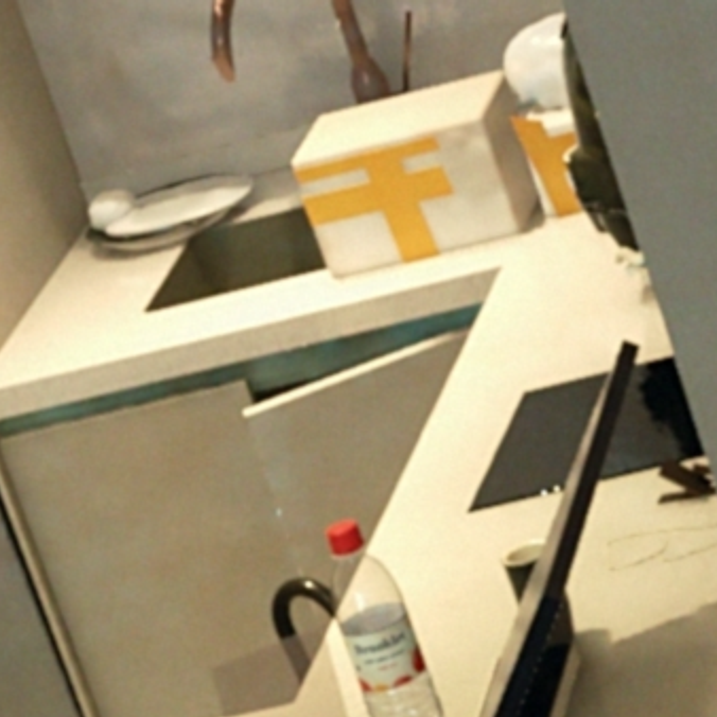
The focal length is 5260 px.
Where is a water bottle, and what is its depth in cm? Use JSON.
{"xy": [401, 715], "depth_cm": 460.9}
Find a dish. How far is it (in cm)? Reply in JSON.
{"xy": [145, 228], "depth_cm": 632.6}
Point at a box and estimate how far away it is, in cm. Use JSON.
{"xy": [435, 151], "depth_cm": 588.6}
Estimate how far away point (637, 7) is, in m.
3.822
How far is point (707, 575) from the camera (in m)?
4.786
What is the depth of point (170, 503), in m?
6.060
